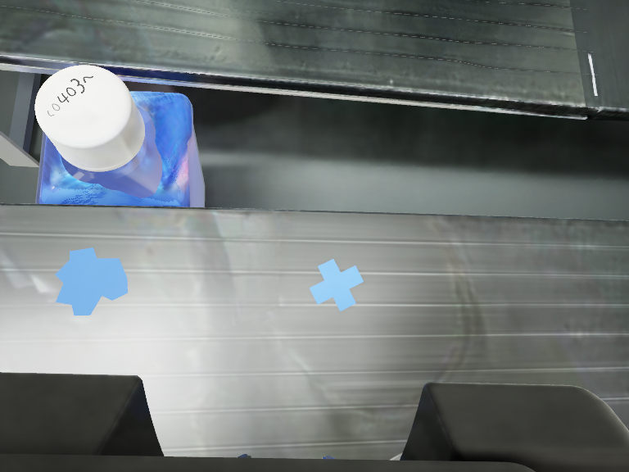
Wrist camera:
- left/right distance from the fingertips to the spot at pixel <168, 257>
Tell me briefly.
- For the spot at pixel <168, 257>: 0.057m left.
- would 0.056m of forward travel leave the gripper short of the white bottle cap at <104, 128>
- yes
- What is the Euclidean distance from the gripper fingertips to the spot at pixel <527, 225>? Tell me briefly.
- Approximately 0.179m.
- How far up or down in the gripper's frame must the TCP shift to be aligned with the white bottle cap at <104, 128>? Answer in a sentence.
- Move the gripper 0.089m up.
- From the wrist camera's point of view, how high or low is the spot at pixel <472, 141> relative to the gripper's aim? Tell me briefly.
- 0.030m up relative to the gripper axis.
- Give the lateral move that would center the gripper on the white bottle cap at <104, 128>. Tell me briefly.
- From here, 0.077m left.
